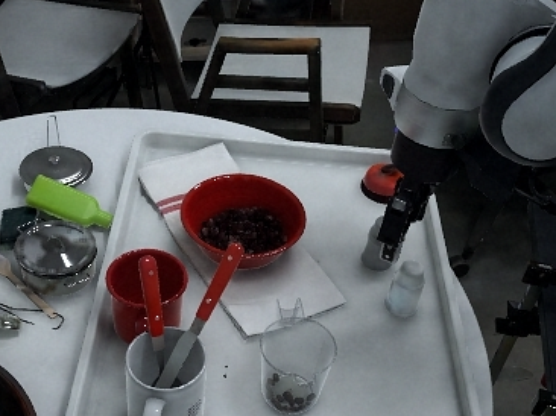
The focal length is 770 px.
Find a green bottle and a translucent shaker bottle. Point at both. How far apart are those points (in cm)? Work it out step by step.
Green bottle: pixel (46, 198), depth: about 102.4 cm
Translucent shaker bottle: pixel (409, 275), depth: about 94.3 cm
Difference in the image plane: about 47.8 cm
Depth difference = 102.4 - 94.3 = 8.1 cm
Straight-line distance = sqrt(difference in the image plane^2 + depth difference^2) = sqrt(47.8^2 + 8.1^2) = 48.5 cm
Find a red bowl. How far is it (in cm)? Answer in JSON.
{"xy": [277, 198], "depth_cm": 105.9}
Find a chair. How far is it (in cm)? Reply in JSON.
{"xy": [236, 82], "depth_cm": 180.7}
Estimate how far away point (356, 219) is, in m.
1.114
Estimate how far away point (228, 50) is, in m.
1.744
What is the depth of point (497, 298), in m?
2.059
